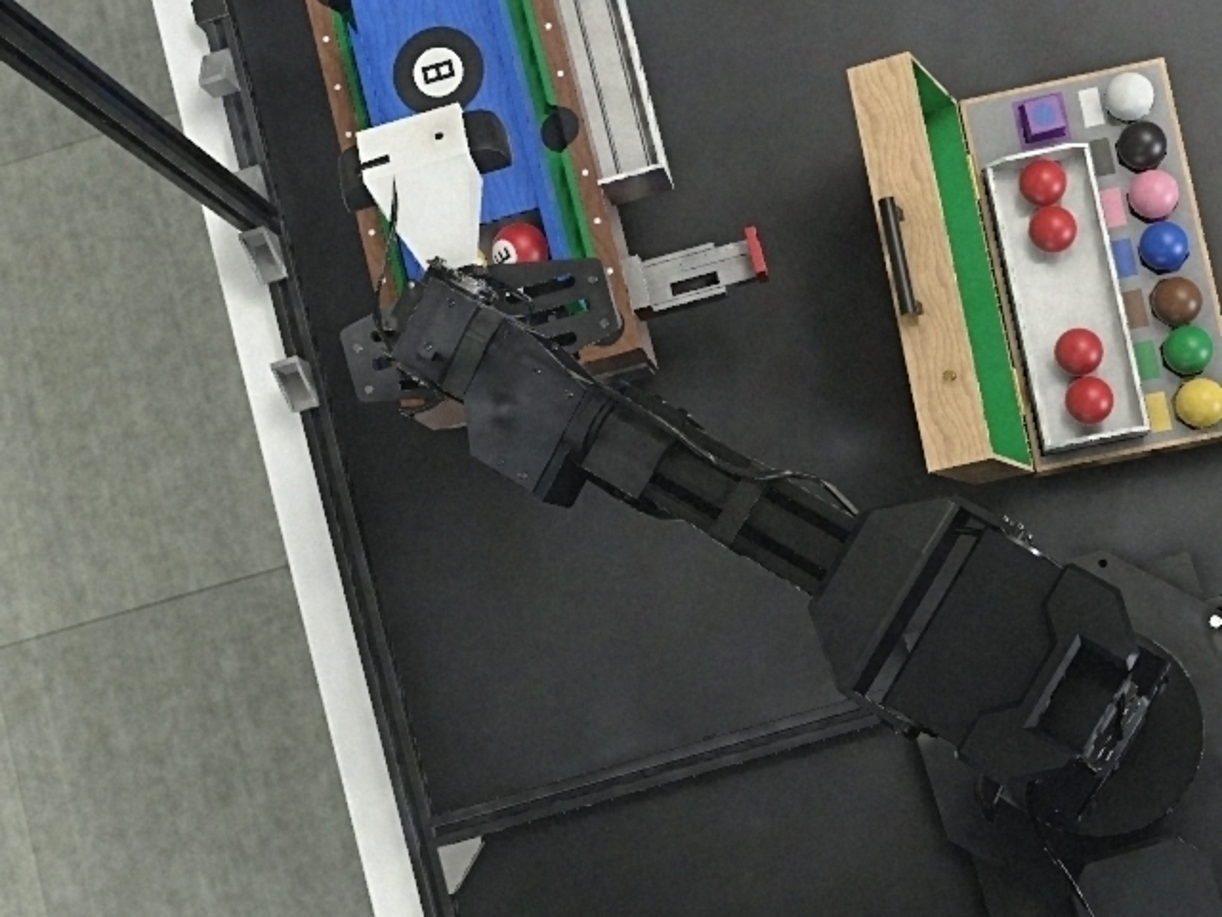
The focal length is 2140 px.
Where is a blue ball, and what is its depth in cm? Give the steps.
Position in the image: (1156, 253)
Endpoints: (1137, 245), (1187, 245)
Size in the image = 1187 − 1137 = 50 px
Actual size ≈ 2.9 cm
Depth = focal length × actual size / size in the image = 2140 × 2.9 / 50 = 124.1 cm
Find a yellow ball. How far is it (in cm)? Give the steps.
Position in the image: (1196, 409)
Endpoints: (1199, 378), (1199, 427)
Size in the image = 427 − 378 = 49 px
Actual size ≈ 3.0 cm
Depth = focal length × actual size / size in the image = 2140 × 3.0 / 49 = 131.0 cm
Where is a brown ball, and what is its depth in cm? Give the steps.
Position in the image: (1184, 298)
Endpoints: (1153, 300), (1202, 300)
Size in the image = 1202 − 1153 = 49 px
Actual size ≈ 2.9 cm
Depth = focal length × actual size / size in the image = 2140 × 2.9 / 49 = 126.7 cm
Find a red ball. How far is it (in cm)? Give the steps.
Position in the image: (1079, 346)
Endpoints: (1053, 352), (1103, 352)
Size in the image = 1103 − 1053 = 50 px
Actual size ≈ 3.0 cm
Depth = focal length × actual size / size in the image = 2140 × 3.0 / 50 = 128.4 cm
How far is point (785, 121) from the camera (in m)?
1.42
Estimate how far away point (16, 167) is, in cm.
228.7
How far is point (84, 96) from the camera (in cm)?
111.2
